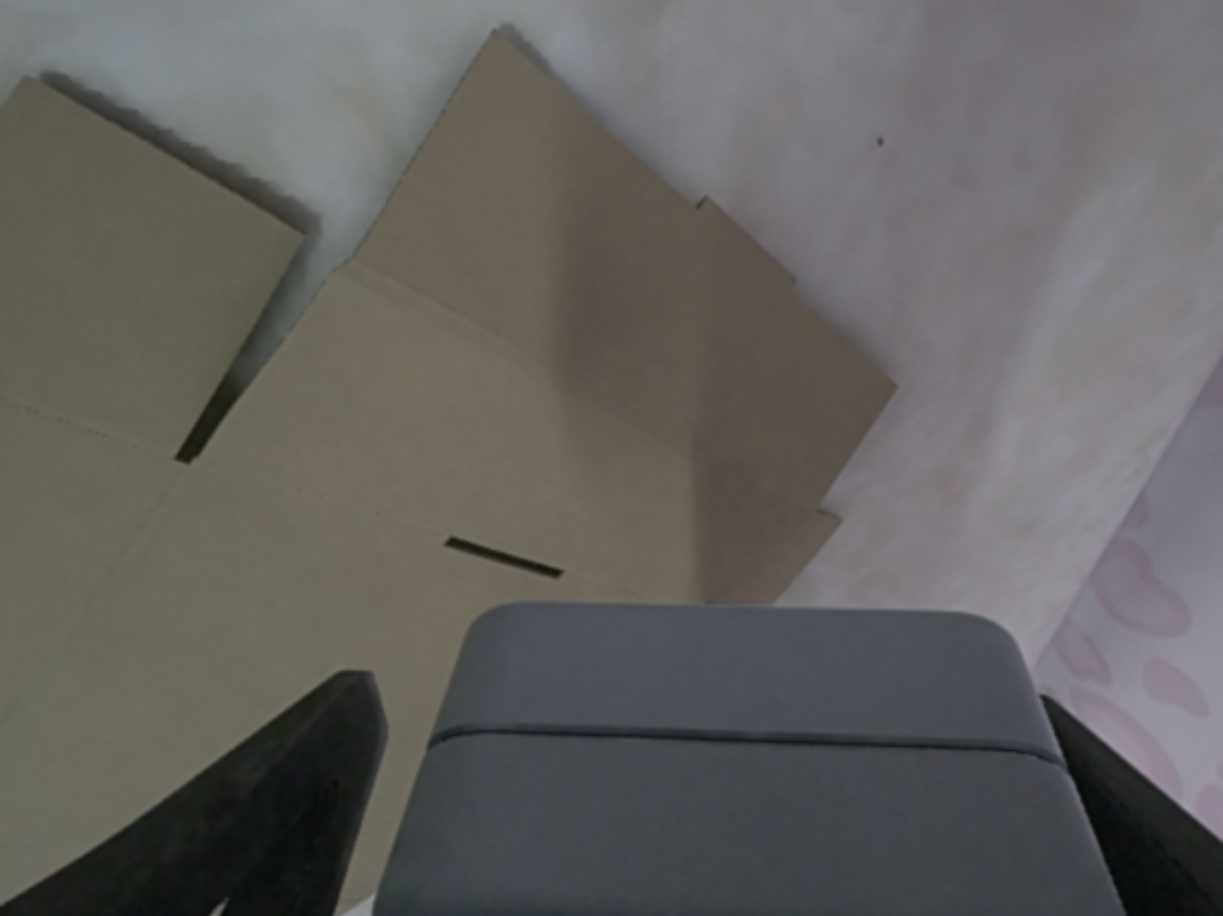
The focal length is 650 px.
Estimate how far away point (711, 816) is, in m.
0.059
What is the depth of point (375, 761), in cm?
9.6
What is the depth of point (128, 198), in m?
0.108
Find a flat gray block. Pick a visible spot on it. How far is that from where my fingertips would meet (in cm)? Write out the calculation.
Where the fingertips would meet: at (685, 720), depth: about 9.5 cm
Flat gray block: at (790, 779), depth: about 6.1 cm
Ahead = object depth - fingertip depth = 6.1 - 9.5 = -3.4 cm
Right of the fingertips: about 1.0 cm
Down from the fingertips: about -1.1 cm
Distance = sqrt(ahead^2 + right^2 + down^2) = sqrt((-3.4)^2 + 1.0^2 + (-1.1)^2) = 3.7 cm
